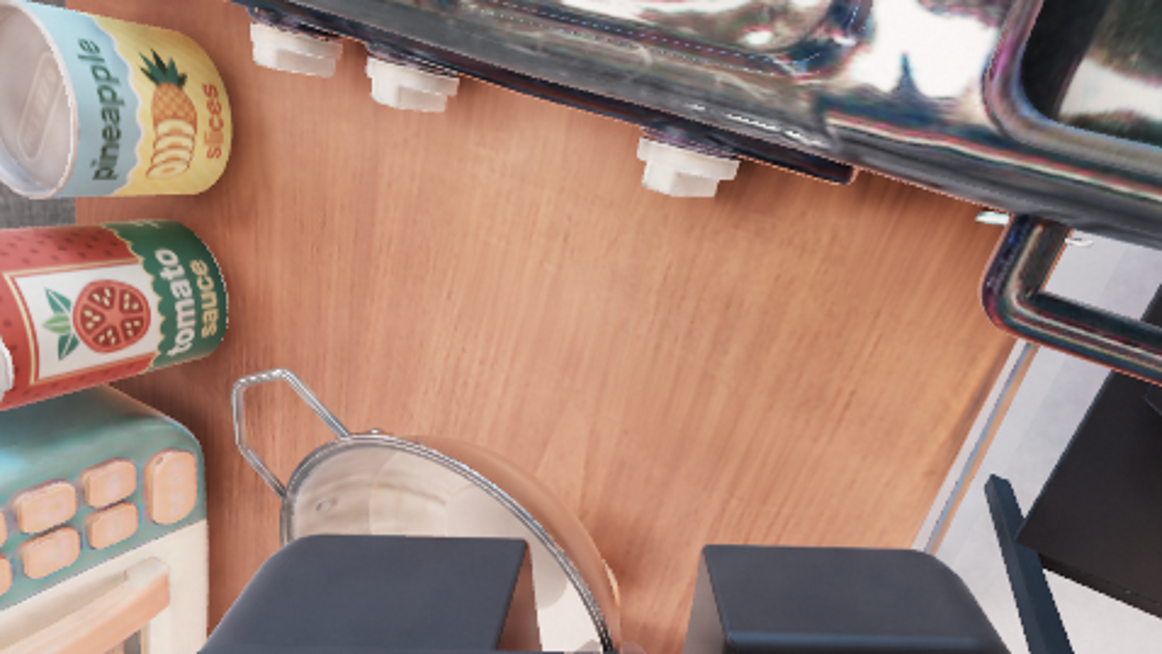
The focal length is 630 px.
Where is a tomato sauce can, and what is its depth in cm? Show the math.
Location: (71, 322)
Opposite edges: (55, 226), (65, 393)
Apparent size = √((65 − 55)² + (393 − 226)²) = 167 px
Real size ≈ 6.3 cm
Distance from the camera = focal length × real size / apparent size = 630 × 6.3 / 167 = 23.8 cm
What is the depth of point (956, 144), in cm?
12.3
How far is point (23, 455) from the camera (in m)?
0.241
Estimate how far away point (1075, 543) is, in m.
0.667
